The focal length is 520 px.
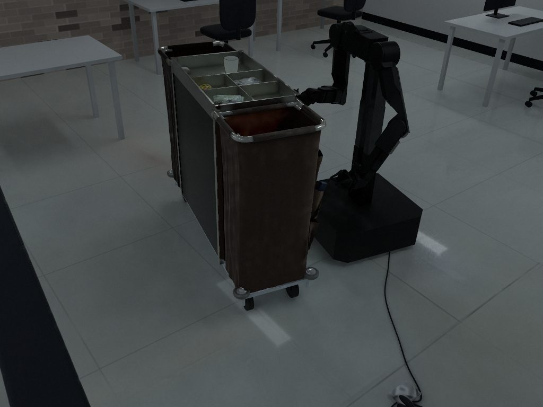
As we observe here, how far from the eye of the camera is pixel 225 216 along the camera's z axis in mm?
2553

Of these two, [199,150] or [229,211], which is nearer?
[229,211]

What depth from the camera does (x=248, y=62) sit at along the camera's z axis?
116.72 inches

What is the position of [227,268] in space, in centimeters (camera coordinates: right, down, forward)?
(-22.8, 33.9, 272.5)

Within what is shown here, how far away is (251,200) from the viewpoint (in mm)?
2298

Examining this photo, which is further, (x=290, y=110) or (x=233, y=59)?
(x=233, y=59)

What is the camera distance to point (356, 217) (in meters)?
3.091

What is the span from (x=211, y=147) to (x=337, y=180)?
0.644 m

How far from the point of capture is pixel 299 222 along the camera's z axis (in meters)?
2.488

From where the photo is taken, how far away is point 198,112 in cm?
261.0

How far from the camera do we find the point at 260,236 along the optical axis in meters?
2.439

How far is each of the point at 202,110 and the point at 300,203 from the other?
0.666m

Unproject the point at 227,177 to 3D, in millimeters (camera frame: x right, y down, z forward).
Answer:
(-201, -118, 2400)

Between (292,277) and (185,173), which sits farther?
(185,173)

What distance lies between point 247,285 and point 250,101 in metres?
0.893

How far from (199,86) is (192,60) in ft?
1.189

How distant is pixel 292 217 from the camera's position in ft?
8.049
